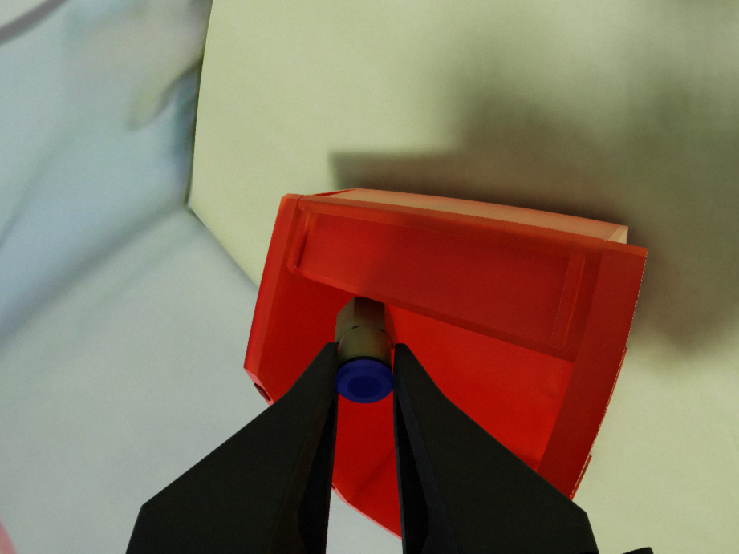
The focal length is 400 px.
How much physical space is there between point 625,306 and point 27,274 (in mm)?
281

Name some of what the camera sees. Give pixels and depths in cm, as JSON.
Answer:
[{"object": "pipe connector", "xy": [366, 370], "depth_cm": 9.8}]

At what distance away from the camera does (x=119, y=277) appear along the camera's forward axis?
0.240 metres

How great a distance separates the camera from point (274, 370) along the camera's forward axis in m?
0.133

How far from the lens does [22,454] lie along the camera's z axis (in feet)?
0.563

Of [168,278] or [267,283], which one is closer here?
[267,283]

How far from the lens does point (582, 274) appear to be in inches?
2.87

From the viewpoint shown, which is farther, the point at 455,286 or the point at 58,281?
the point at 58,281

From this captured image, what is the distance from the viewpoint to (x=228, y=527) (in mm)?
41

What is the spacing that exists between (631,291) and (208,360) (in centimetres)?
24.7

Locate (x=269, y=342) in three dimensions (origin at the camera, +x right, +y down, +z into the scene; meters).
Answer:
(-0.033, 0.022, 0.129)

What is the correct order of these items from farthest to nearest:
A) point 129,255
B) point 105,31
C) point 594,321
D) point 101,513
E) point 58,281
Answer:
point 129,255 → point 58,281 → point 101,513 → point 105,31 → point 594,321

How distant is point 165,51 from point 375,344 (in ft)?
0.549

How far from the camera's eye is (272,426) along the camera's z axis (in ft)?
0.216

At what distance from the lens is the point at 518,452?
0.179 meters

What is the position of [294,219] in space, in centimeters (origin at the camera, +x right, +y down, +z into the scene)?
(-2.4, -1.9, 12.6)

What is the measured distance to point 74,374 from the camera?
0.683ft

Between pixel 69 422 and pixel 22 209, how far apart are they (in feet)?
0.444
